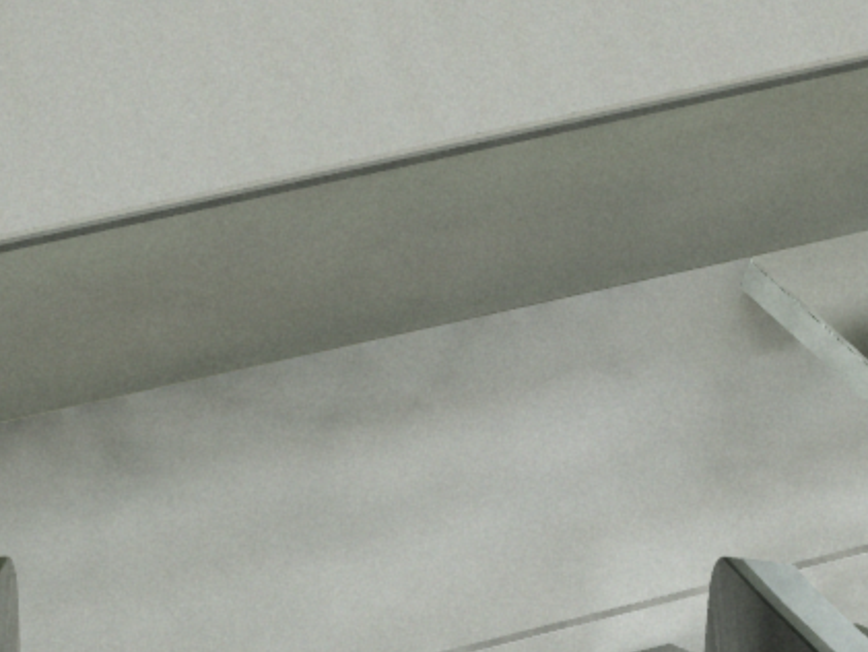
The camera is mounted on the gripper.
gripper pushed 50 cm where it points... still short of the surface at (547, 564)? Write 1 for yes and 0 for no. 0
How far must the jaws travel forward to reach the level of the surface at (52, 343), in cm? around 5.0 cm
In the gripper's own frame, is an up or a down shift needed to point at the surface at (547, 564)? down
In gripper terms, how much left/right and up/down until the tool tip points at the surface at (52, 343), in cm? left: 3.5 cm, up: 2.0 cm
